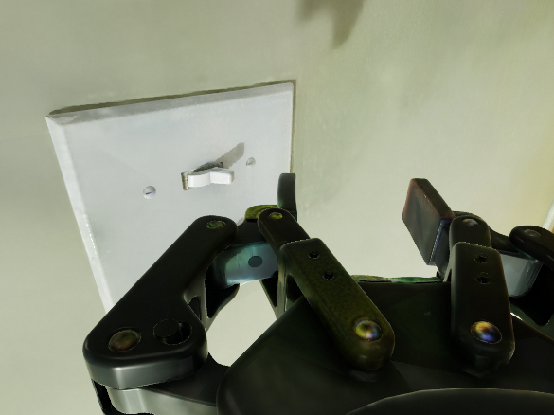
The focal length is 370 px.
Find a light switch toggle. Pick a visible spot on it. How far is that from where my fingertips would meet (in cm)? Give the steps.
Where the fingertips would meet: pixel (352, 191), depth ≈ 17.1 cm
Light switch toggle: pixel (216, 172), depth ≈ 19.4 cm
Forward = object depth - fingertip depth = 19.4 - 17.1 = 2.3 cm
Right of the fingertips ≈ -6.8 cm
Down from the fingertips ≈ -1.2 cm
Distance = √(forward² + right² + down²) = √(2.3² + (-6.8)² + (-1.2)²) = 7.3 cm
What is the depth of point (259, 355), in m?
0.08
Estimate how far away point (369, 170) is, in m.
0.32
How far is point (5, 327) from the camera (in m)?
0.16
